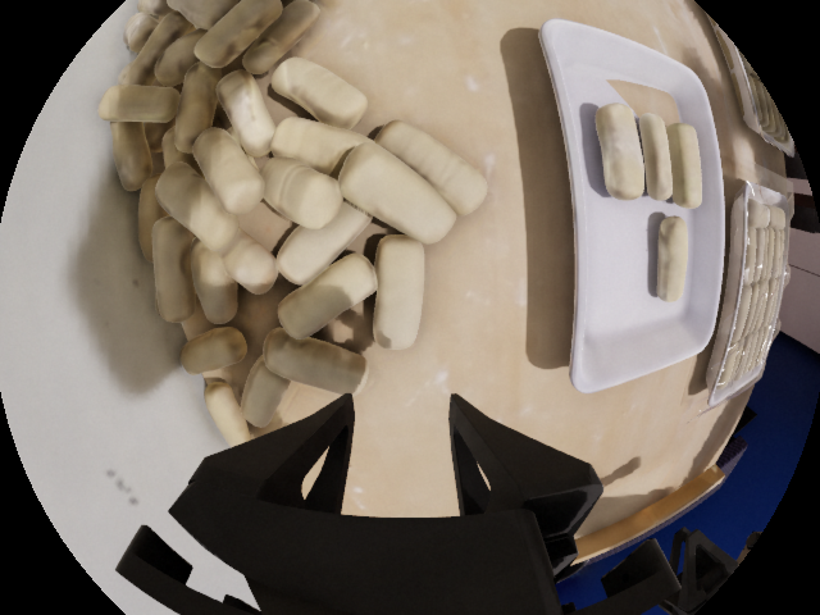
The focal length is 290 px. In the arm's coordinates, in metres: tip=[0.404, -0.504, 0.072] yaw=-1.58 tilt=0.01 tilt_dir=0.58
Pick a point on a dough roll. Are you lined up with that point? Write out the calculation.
Dough roll: pixel (406, 282)
Spot straight below the gripper: (404, 340)
Error right in the image ~ 0.002 m
Error up in the image ~ 0.043 m
Image right, in the arm's axes = (cos(yaw), sin(yaw)) = (cos(-1.58), sin(-1.58)) = (-0.009, -1.000)
Image up, in the arm's axes = (-sin(yaw), cos(yaw)) = (1.000, -0.009)
Move = error right * image right + error up * image up = 0.002 * (-0.009, -1.000) + 0.043 * (1.000, -0.009) = (0.043, -0.002) m
Target = tip + move = (0.404, -0.504) + (0.043, -0.002) = (0.447, -0.506) m
Distance to move = sqrt(0.043**2 + (-0.002)**2) = 0.043 m
Lined up (within 0.02 m)? 0.043 >= 0.02, so no
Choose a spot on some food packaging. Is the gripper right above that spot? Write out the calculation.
Food packaging: pixel (730, 368)
Spot straight below the gripper: (404, 340)
Error right in the image ~ 0.338 m
Error up in the image ~ -0.031 m
Image right, in the arm's axes = (cos(yaw), sin(yaw)) = (cos(-1.58), sin(-1.58)) = (-0.009, -1.000)
Image up, in the arm's axes = (-sin(yaw), cos(yaw)) = (1.000, -0.009)
Move = error right * image right + error up * image up = 0.338 * (-0.009, -1.000) + (-0.031) * (1.000, -0.009) = (-0.034, -0.338) m
Target = tip + move = (0.404, -0.504) + (-0.034, -0.338) = (0.370, -0.842) m
Distance to move = sqrt((-0.034)**2 + (-0.338)**2) = 0.340 m
Lined up (within 0.02 m)? 0.340 >= 0.02, so no
